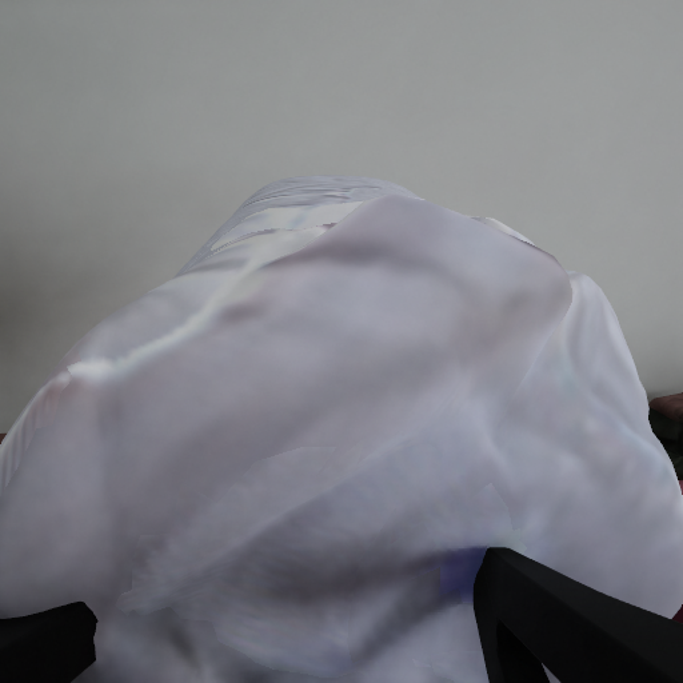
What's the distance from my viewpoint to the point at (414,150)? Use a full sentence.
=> The distance from the camera to the point at (414,150) is 607 mm.
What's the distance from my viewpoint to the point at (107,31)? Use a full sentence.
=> The distance from the camera to the point at (107,31) is 555 mm.
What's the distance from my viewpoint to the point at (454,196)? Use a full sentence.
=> The distance from the camera to the point at (454,196) is 624 mm.
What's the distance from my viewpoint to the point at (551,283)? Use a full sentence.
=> The distance from the camera to the point at (551,283) is 71 mm.
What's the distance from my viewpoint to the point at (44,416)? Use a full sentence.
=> The distance from the camera to the point at (44,416) is 59 mm.
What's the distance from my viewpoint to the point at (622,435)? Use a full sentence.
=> The distance from the camera to the point at (622,435) is 89 mm.
